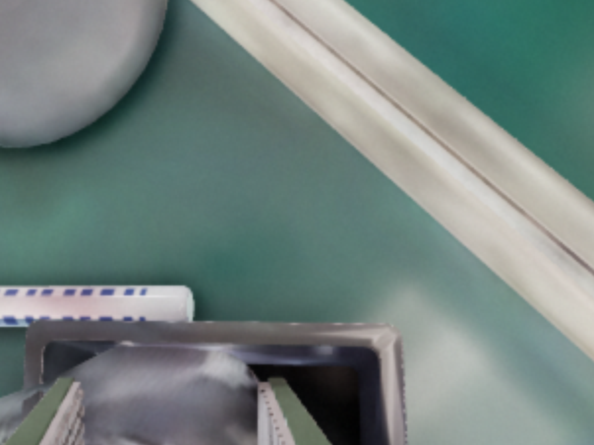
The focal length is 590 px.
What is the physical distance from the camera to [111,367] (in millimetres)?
175

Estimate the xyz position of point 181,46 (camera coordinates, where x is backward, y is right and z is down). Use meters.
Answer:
(-0.249, -0.051, -0.075)

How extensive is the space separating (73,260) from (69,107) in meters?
0.064

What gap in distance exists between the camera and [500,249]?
226 millimetres

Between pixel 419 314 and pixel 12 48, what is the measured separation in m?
0.191

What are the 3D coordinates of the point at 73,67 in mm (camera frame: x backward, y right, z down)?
(-227, -91, -63)

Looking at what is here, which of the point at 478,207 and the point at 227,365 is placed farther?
the point at 478,207

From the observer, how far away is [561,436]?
0.217 m

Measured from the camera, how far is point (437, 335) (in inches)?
8.81

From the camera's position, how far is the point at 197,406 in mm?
181

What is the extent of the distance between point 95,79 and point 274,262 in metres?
0.104

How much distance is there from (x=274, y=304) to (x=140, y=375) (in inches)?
2.63

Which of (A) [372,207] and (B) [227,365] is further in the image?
(A) [372,207]

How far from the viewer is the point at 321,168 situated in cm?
23.6

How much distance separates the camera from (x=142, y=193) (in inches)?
9.40

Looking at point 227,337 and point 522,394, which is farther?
point 522,394

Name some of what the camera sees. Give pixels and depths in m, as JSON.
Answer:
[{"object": "round gray disc", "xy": [48, 36], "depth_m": 0.225}]

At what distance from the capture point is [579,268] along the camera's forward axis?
229 mm
